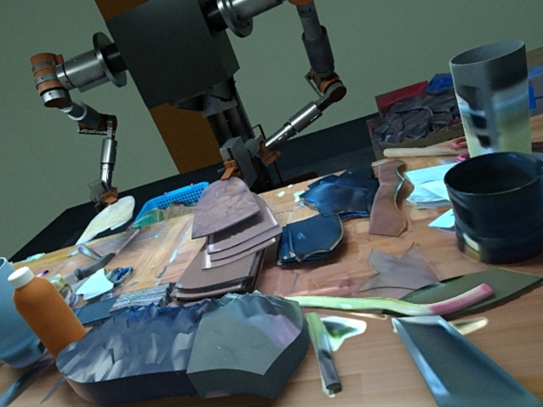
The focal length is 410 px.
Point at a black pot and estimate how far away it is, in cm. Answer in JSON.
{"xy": [492, 194], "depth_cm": 58.7}
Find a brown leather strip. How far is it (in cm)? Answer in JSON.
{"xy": [387, 214], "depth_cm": 86.4}
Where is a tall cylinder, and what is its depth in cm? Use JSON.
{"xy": [493, 85], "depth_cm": 71.7}
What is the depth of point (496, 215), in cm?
60.2
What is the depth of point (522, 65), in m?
0.708
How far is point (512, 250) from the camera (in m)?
0.620
